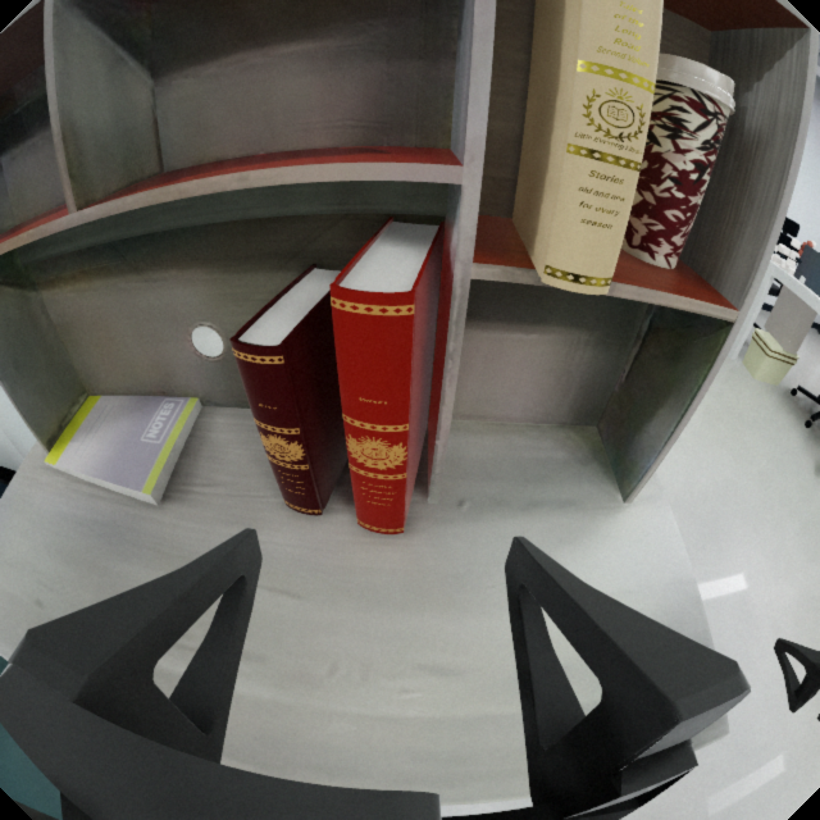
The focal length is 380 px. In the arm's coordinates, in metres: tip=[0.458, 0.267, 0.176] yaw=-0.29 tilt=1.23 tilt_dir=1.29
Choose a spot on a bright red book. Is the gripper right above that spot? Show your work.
Bright red book: at (373, 318)
Spot straight below the gripper: (390, 669)
Offset right in the image ~ -0.015 m
Offset up in the image ~ 0.148 m
Image right, in the arm's axes = (cos(yaw), sin(yaw)) = (cos(-0.29), sin(-0.29)) = (0.958, -0.286)
Image up, in the arm's axes = (-sin(yaw), cos(yaw)) = (0.286, 0.958)
Move = offset right * image right + offset up * image up = -0.015 * (0.958, -0.286) + 0.148 * (0.286, 0.958) = (0.028, 0.146) m
Target = tip + move = (0.458, 0.267) + (0.028, 0.146) = (0.486, 0.413) m
Distance to move = sqrt(0.028**2 + 0.146**2) = 0.149 m
Lined up (within 0.02 m)? 0.149 >= 0.02, so no
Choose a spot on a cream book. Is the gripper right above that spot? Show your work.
Cream book: at (610, 110)
Spot straight below the gripper: (390, 669)
Offset right in the image ~ 0.105 m
Offset up in the image ~ 0.158 m
Image right, in the arm's axes = (cos(yaw), sin(yaw)) = (cos(-0.29), sin(-0.29)) = (0.958, -0.286)
Image up, in the arm's axes = (-sin(yaw), cos(yaw)) = (0.286, 0.958)
Move = offset right * image right + offset up * image up = 0.105 * (0.958, -0.286) + 0.158 * (0.286, 0.958) = (0.146, 0.121) m
Target = tip + move = (0.458, 0.267) + (0.146, 0.121) = (0.604, 0.388) m
Distance to move = sqrt(0.146**2 + 0.121**2) = 0.190 m
Lined up (within 0.02 m)? 0.190 >= 0.02, so no
